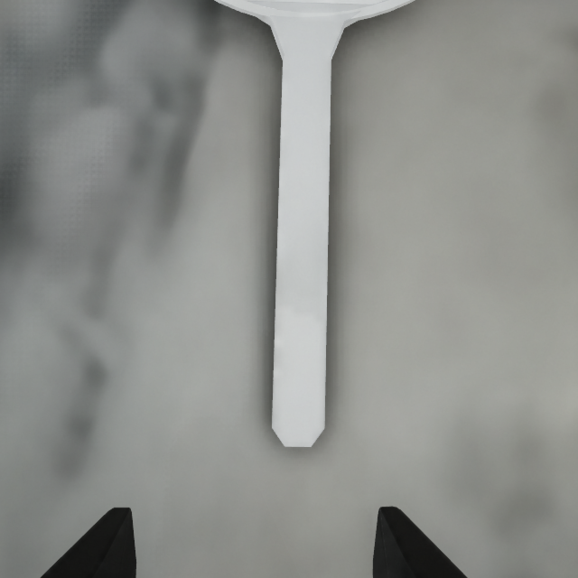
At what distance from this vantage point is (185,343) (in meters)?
0.173

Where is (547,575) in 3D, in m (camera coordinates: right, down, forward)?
(0.069, 0.077, 0.170)

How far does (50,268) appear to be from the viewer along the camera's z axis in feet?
0.572

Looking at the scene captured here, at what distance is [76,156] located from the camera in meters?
0.178

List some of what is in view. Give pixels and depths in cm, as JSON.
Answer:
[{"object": "white round utensil", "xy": [300, 204], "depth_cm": 16.4}]

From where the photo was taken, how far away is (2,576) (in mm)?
166

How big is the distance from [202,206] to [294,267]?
3.3 cm

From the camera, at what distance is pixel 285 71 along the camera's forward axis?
163 millimetres

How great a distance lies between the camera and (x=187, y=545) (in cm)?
16.8

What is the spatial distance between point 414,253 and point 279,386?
53mm

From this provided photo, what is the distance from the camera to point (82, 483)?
0.554ft

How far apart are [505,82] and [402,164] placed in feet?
0.129

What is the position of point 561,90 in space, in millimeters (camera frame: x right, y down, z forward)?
(79, -57, 184)

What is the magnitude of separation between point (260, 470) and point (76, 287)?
0.232 feet

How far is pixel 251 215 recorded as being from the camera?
0.178 metres
